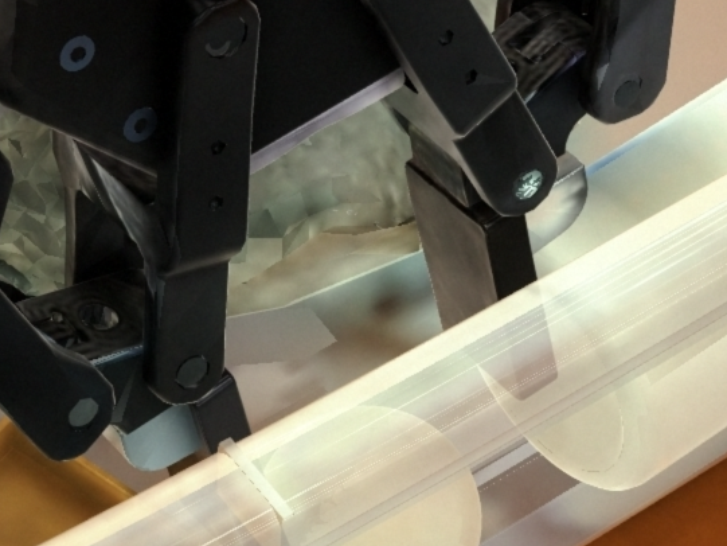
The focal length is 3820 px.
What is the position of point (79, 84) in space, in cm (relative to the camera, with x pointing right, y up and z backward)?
(-3.7, 2.5, -49.8)

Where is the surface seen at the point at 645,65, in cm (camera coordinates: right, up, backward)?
(4.1, 3.0, -55.4)

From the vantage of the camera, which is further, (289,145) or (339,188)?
(339,188)

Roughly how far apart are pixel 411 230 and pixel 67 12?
162 mm

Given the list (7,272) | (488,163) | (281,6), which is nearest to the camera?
(281,6)

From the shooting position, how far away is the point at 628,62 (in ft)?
1.809

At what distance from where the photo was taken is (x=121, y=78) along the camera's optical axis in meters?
0.501

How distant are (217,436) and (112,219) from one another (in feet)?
0.125

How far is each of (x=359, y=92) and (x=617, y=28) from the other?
0.043m

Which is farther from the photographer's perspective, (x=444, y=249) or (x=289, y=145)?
(x=444, y=249)

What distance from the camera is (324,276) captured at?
0.640m

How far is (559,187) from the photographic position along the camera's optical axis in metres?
0.565

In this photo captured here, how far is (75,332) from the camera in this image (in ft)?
1.751

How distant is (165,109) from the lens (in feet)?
1.663

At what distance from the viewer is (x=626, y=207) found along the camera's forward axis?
594 millimetres

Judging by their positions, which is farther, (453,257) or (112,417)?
(453,257)

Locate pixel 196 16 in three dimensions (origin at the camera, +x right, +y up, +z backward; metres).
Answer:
(-0.022, 0.033, -0.496)

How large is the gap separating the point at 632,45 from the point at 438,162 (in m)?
0.034

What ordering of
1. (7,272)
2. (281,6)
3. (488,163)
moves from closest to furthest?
(281,6) < (488,163) < (7,272)

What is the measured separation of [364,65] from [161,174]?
3.3cm

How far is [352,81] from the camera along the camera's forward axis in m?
0.525

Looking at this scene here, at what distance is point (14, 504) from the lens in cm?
60.8
